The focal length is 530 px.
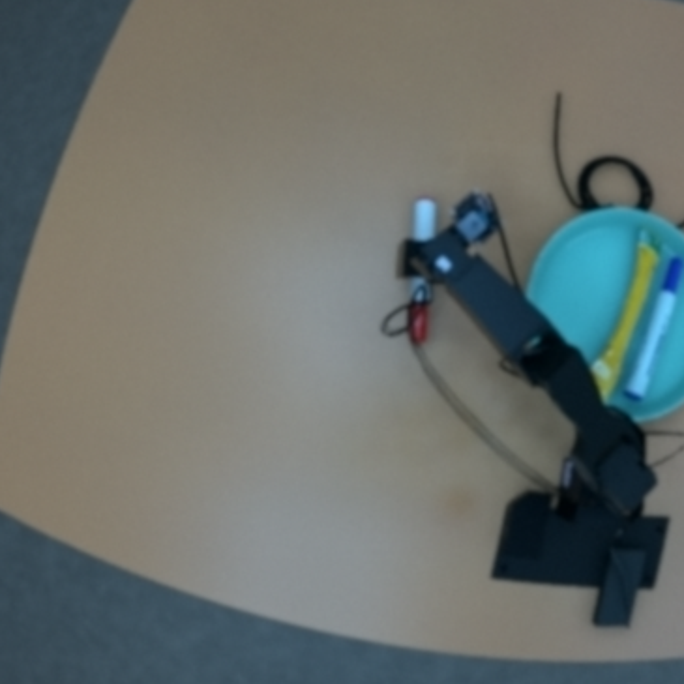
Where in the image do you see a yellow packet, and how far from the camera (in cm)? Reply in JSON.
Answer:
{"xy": [608, 368], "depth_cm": 40.4}

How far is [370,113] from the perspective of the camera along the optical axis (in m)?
0.516

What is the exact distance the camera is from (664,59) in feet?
1.555

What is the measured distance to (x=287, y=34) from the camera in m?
0.549

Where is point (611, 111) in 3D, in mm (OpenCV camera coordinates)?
(289, -234, 476)

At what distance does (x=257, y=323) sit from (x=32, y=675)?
1.554 m

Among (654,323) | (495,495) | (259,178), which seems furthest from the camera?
(259,178)

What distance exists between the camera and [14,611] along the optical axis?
127.2 centimetres

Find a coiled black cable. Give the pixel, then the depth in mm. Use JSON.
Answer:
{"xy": [641, 182], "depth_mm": 457}

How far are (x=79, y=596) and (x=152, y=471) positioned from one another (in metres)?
1.102

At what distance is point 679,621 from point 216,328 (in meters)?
0.535

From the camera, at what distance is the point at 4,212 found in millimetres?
1481

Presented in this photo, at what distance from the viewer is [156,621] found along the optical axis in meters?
1.214

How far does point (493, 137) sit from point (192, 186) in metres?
0.320

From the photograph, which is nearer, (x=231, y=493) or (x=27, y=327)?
(x=231, y=493)

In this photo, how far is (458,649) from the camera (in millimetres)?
427

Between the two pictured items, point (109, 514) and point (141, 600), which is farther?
point (141, 600)

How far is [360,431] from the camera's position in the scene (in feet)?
1.545

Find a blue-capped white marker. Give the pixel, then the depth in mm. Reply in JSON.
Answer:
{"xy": [647, 360], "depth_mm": 398}

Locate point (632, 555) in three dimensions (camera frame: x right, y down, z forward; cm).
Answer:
(25.1, 19.9, 40.2)
